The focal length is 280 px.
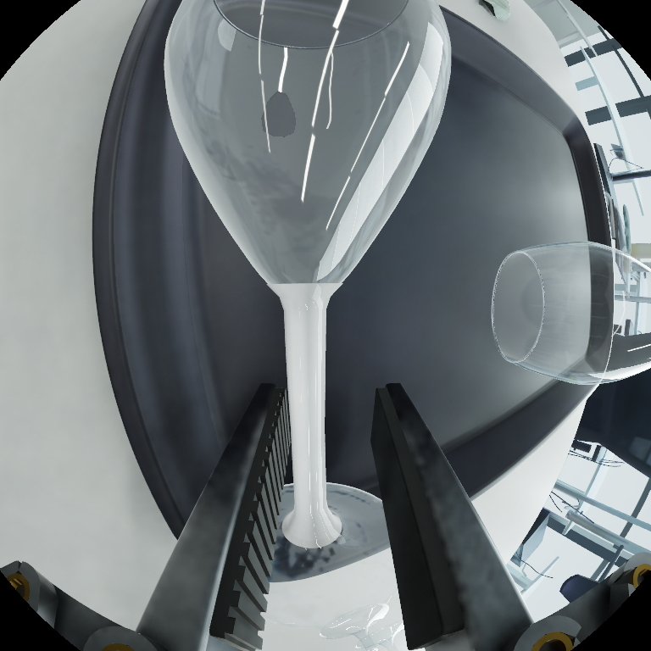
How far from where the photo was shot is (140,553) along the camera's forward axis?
0.280 ft

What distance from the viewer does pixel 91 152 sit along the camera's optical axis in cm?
6.6

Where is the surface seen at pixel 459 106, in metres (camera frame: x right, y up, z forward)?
(0.080, 0.131, 0.118)

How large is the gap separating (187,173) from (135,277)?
0.141 ft

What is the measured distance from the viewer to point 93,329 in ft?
0.250

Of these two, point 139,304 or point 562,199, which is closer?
point 139,304

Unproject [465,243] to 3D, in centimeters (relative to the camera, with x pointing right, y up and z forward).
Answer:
(7.1, 4.1, 12.5)

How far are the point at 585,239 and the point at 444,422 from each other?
0.262 m

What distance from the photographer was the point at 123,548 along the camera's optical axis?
0.082 m

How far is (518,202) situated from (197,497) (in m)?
0.229

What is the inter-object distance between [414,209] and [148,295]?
108 millimetres

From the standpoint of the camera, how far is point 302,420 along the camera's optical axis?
0.062m

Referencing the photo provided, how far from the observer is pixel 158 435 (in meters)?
0.065

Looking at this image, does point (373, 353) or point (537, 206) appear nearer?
point (373, 353)

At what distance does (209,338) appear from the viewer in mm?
89

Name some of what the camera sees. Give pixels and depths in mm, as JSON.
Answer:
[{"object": "clear wine glass", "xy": [598, 296], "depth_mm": 77}]

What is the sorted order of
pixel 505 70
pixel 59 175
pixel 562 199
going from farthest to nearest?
pixel 562 199 > pixel 505 70 > pixel 59 175

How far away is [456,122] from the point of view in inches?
4.65
